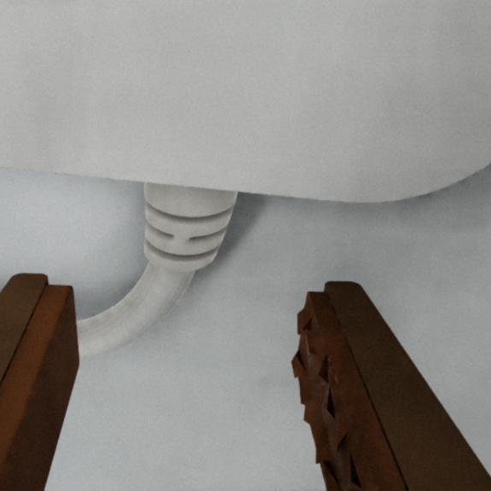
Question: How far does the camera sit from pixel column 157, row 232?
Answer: 74 millimeters

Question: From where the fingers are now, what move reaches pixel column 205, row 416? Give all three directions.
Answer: right by 4 millimeters / down by 52 millimeters / forward by 38 millimeters

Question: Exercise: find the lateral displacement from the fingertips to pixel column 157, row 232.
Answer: left by 4 millimeters

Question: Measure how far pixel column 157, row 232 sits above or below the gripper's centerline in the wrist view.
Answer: up by 8 millimeters

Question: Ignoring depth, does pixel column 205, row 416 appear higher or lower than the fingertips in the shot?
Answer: lower

